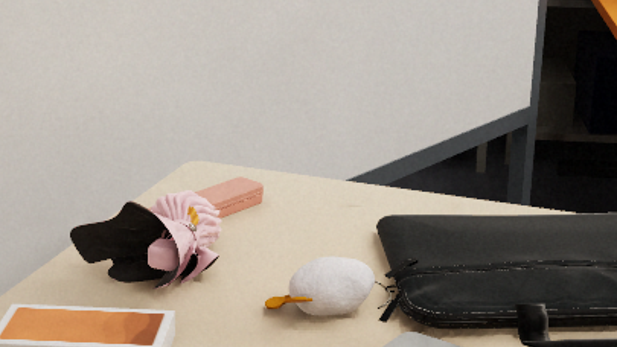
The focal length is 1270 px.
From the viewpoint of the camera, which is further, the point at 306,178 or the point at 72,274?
the point at 306,178

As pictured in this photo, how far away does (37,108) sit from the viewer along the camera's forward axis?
1778 mm

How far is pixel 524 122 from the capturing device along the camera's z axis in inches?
113.83

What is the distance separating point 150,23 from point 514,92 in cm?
115.4

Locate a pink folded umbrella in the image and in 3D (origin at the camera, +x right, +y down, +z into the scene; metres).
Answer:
(185, 241), at (-0.136, 0.075, 1.399)

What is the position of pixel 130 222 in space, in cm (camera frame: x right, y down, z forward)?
(-20.0, 5.6, 142.6)

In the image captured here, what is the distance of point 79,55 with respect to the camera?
1.816 metres

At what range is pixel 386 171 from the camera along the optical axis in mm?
2490

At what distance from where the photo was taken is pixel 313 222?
5.269 ft

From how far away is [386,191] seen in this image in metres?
1.722

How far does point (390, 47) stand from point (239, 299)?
1116 millimetres

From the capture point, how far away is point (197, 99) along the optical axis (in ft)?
6.650

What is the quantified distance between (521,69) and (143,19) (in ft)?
3.872

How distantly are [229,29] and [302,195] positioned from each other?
452mm

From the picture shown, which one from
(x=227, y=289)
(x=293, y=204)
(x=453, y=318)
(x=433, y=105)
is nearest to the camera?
(x=453, y=318)

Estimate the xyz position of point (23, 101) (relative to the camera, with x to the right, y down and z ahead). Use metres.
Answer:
(-0.391, -0.099, 1.756)

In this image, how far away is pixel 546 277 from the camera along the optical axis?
1.382 metres

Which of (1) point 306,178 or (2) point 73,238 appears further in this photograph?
(1) point 306,178
